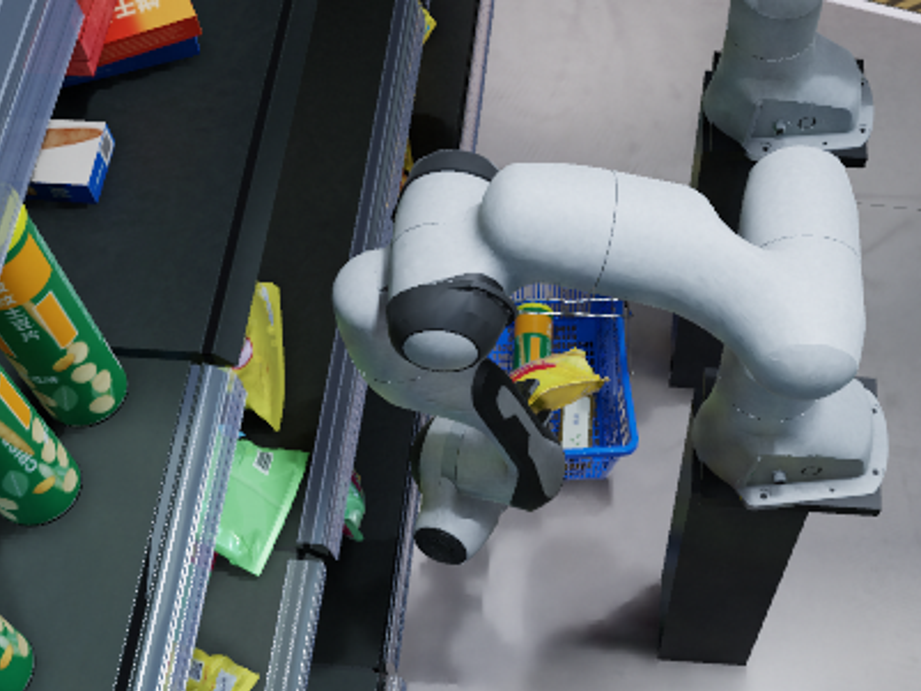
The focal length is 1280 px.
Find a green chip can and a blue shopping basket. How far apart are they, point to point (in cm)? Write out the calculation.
Green chip can: pixel (21, 317), depth ~ 89.2 cm
Blue shopping basket: pixel (609, 331), depth ~ 217.9 cm
Difference in the image plane ~ 46.9 cm
Depth difference = 217.9 - 89.2 = 128.7 cm
Straight-line distance = sqrt(difference in the image plane**2 + depth difference**2) = sqrt(46.9**2 + 128.7**2) = 137.0 cm
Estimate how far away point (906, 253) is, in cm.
239.1
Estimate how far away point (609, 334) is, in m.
2.178
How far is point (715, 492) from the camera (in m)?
1.452
